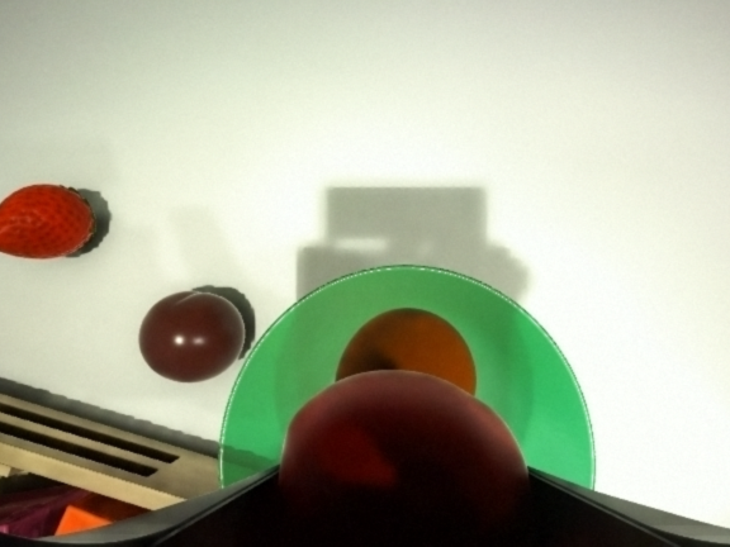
For this image, determine the depth of the toy plum at (179, 323). Reply in plain English. The camera is separated from the toy plum at (179, 323) by 20.8 cm.
In terms of distance to the camera, which is greater: the spot at (67, 383) or the red toy strawberry at (9, 226)? Reply in plain English. When the spot at (67, 383) and the red toy strawberry at (9, 226) are compared by camera distance, the farther is the spot at (67, 383).
distance camera the spot at (190, 451)
Reply in plain English. Relative to the camera, the spot at (190, 451) sits at a depth of 24.6 cm.
Which object, the spot at (648, 86) or the spot at (351, 426), has more distance to the camera? Reply in plain English. Of the spot at (648, 86) and the spot at (351, 426), the more distant from the viewpoint is the spot at (648, 86).
In the actual world, the spot at (351, 426) is how far from the spot at (66, 194)? Reply in plain English. From the spot at (351, 426) to the spot at (66, 194) it is 23.9 cm.
How far is the toy plum at (179, 323) from the red toy strawberry at (9, 226)? Reply in plain English. The toy plum at (179, 323) and the red toy strawberry at (9, 226) are 10.9 cm apart.
Give me the depth of the spot at (66, 194). Reply in plain English. Seen from the camera, the spot at (66, 194) lies at a depth of 24.4 cm.
